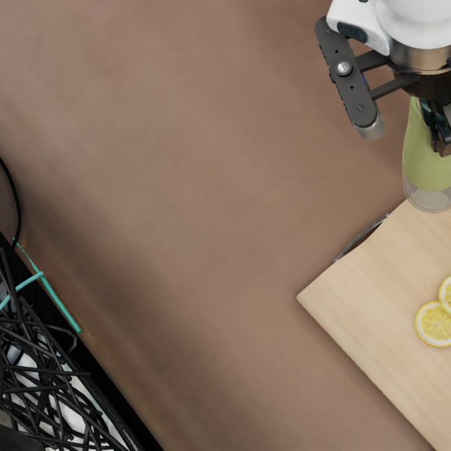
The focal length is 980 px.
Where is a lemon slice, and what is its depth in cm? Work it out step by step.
Position in the image: (429, 320)
Endpoints: (424, 342), (447, 313)
Size in the image = √((447 − 424)² + (342 − 313)²) = 37 px
Real size ≈ 4.8 cm
Distance = focal length × real size / size in the image = 980 × 4.8 / 37 = 127.1 cm
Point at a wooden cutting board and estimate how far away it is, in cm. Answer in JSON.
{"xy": [385, 299], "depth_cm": 125.5}
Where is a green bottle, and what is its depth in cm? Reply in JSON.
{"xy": [450, 197], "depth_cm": 115.2}
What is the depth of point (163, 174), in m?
1.378
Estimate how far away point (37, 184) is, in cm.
140.2
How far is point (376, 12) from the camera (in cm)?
82.6
